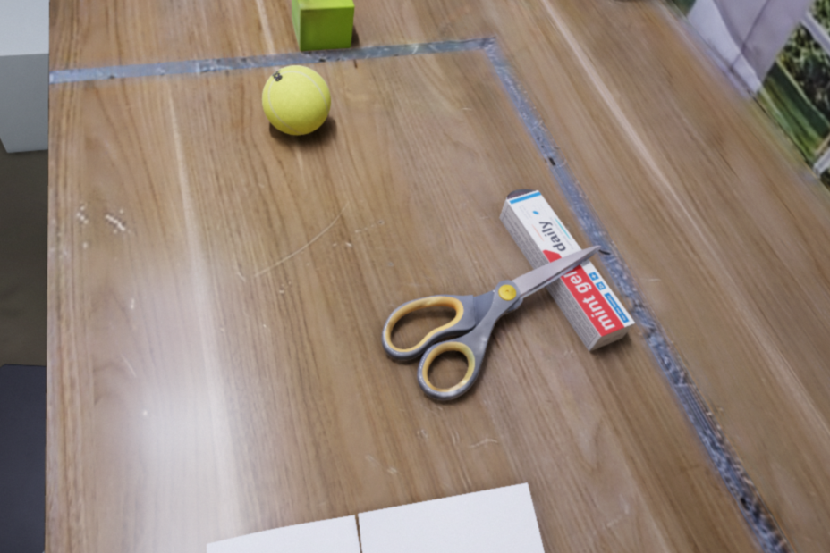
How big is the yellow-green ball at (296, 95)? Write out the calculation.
True size ≈ 6.3 cm
Endpoints: (296, 65), (296, 134)
Size in the image = 134 − 65 = 69 px
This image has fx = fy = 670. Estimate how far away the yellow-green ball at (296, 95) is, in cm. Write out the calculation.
Distance from the camera = focal length × true size / size in the image = 670 × 6.3 / 69 = 61.2 cm
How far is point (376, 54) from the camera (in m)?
0.737
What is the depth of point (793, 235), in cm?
64.7
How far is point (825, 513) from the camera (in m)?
0.489
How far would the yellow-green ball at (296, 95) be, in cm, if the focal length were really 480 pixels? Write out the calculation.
Distance from the camera = focal length × true size / size in the image = 480 × 6.3 / 69 = 43.8 cm
